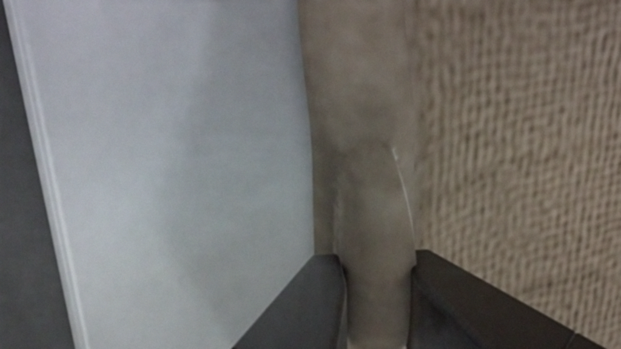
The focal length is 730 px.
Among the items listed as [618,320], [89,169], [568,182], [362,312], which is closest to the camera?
[362,312]

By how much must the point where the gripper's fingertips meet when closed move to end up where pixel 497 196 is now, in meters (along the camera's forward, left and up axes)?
(0.025, -0.026, 0.013)

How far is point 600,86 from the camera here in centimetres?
13.6

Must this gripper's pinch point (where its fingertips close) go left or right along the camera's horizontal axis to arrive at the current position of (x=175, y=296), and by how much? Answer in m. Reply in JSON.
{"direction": "left", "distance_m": 0.033}

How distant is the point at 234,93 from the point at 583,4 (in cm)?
6.3

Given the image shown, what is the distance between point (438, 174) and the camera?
0.393 ft

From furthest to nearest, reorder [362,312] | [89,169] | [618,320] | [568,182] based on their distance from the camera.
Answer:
[618,320] → [568,182] → [89,169] → [362,312]

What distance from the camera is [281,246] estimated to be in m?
0.14

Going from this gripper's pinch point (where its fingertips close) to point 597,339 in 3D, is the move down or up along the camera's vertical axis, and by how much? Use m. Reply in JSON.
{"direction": "down", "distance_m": 0.020}

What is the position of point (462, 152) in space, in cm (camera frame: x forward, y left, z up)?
(12.3, -2.6, 0.4)

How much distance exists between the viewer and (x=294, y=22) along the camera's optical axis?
0.12 meters

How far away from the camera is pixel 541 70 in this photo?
12.8cm

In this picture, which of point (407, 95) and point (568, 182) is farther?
point (568, 182)

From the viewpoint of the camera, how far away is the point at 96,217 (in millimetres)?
123

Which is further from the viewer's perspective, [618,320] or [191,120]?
[618,320]

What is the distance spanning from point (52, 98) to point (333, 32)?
0.04m

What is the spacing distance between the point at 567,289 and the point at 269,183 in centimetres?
6.7

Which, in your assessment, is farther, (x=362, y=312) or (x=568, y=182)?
(x=568, y=182)

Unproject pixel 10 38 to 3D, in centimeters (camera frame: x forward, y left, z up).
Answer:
(84.6, 34.9, 15.8)

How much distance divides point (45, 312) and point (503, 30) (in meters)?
0.96

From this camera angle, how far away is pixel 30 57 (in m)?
0.11

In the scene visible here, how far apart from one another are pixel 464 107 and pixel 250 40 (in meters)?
0.04

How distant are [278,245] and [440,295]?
0.06m

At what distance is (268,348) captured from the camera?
0.07m

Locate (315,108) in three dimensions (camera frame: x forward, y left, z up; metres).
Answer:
(0.106, -0.001, 0.010)

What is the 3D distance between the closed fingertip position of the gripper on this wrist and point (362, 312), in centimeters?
1.0

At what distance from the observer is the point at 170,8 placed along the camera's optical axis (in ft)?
0.38
